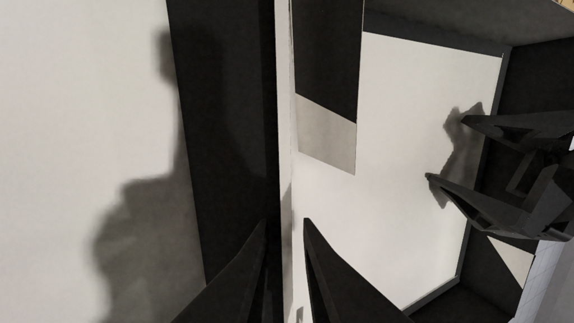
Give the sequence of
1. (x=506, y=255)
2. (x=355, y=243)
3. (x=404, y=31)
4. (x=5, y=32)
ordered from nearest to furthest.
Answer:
(x=5, y=32)
(x=404, y=31)
(x=355, y=243)
(x=506, y=255)

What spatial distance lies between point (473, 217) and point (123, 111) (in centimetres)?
32.8

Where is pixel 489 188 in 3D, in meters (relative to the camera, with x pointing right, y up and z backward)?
(0.294, -0.039, -0.293)

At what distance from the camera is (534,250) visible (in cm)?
26.0

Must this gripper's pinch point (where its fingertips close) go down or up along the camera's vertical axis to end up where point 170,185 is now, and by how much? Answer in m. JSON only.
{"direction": "up", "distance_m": 0.021}

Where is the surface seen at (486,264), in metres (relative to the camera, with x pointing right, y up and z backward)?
(0.304, -0.158, -0.307)

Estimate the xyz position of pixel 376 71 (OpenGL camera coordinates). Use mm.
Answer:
(77, 77, -172)

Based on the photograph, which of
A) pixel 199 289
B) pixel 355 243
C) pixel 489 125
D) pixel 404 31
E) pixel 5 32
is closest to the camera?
pixel 5 32

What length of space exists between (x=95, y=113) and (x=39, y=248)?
0.075m

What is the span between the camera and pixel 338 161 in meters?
0.113

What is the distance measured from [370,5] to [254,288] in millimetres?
188

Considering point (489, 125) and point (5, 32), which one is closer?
point (5, 32)

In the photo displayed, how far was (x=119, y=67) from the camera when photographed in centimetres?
10.2

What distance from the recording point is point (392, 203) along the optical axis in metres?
0.220

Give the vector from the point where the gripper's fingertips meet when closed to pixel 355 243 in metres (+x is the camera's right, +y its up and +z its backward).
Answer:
(0.071, -0.049, -0.099)

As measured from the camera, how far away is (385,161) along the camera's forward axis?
20.2 centimetres

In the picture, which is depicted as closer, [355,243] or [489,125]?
[355,243]

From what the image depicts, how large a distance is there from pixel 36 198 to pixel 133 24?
0.099 metres

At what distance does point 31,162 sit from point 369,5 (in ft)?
0.722

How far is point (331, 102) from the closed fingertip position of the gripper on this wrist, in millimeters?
71

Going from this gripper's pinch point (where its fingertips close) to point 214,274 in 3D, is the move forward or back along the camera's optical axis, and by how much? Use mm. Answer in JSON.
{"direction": "forward", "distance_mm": 31}

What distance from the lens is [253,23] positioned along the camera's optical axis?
89mm

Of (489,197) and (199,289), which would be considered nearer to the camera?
(199,289)

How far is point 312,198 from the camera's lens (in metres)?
0.172

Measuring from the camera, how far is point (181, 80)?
111 millimetres

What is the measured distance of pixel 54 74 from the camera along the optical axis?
3.67 inches

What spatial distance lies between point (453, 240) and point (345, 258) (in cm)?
21.7
